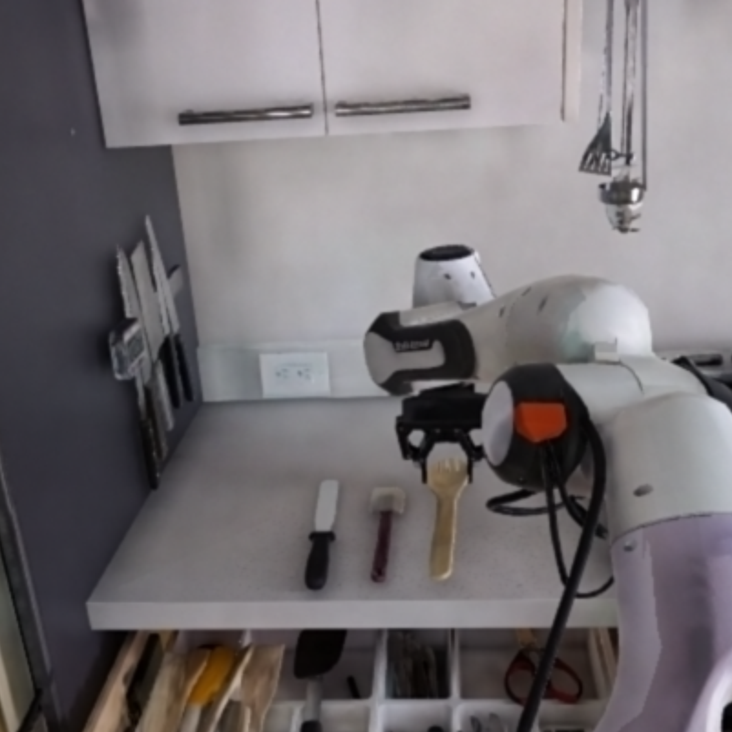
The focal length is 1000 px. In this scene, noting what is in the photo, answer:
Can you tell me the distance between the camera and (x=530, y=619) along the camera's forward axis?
3.902ft

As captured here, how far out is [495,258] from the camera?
169.6 centimetres

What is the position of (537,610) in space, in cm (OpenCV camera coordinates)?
(20.4, 29.2, 118.4)

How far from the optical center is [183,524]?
139.4 centimetres

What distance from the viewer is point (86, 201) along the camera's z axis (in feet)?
4.20

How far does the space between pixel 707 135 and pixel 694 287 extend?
24.6 centimetres

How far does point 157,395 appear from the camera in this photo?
59.18 inches

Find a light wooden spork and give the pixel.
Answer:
[442,561]

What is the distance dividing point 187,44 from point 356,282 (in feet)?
1.81

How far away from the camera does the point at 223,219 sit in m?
1.71

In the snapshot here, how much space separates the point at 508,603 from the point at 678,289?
29.28 inches

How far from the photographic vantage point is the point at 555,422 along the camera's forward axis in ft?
2.36

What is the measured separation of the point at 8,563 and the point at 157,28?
687mm

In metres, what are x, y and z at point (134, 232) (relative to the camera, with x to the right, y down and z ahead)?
(-0.336, -0.192, 1.458)

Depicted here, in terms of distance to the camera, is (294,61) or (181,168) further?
(181,168)

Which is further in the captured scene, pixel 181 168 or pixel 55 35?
pixel 181 168

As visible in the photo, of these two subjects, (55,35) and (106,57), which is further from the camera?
(106,57)

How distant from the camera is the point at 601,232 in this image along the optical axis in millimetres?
1668
